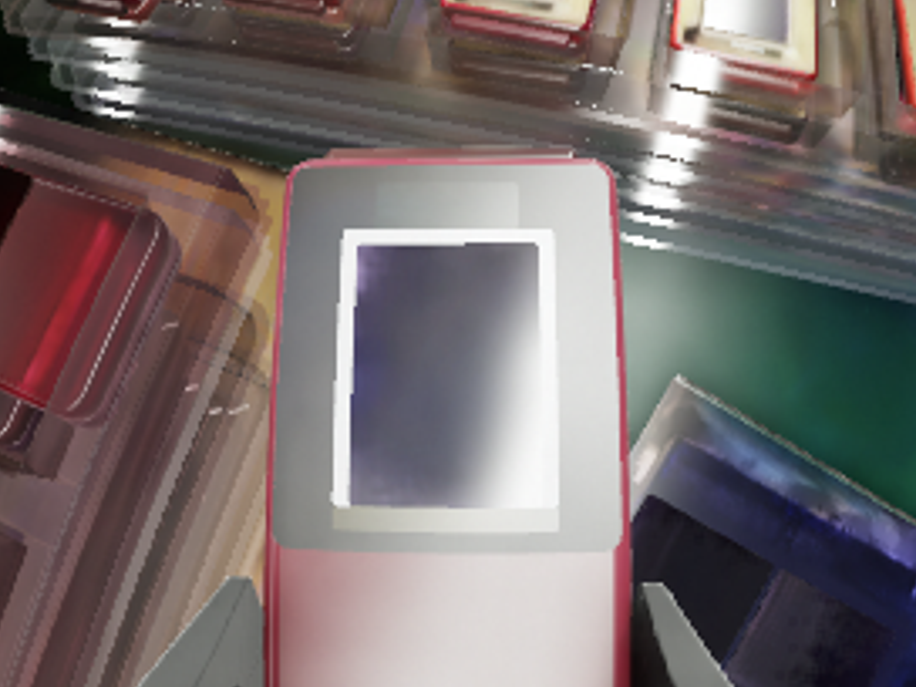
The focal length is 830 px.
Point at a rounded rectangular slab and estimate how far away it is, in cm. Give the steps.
Location: (429, 463)
Opposite edges: (266, 488), (628, 488)
Apparent size = 628 - 266 = 362 px
Actual size ≈ 5.2 cm
Distance = focal length × actual size / apparent size = 830 × 5.2 / 362 = 11.9 cm
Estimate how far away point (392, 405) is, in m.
0.118
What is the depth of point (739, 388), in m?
0.341
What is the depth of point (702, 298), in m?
0.360
